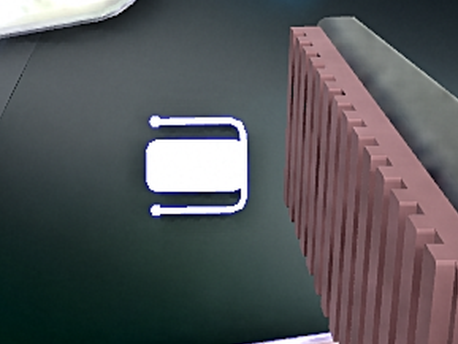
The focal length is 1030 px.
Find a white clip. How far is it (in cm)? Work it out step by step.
Location: (216, 165)
Opposite edges: (147, 166), (246, 166)
Size in pixels = 246 - 147 = 99 px
Real size ≈ 2.0 cm
Distance from the camera = focal length × real size / size in pixels = 1030 × 2.0 / 99 = 20.8 cm
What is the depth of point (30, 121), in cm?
21.7
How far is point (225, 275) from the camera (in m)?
0.212
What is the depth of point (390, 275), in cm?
6.5
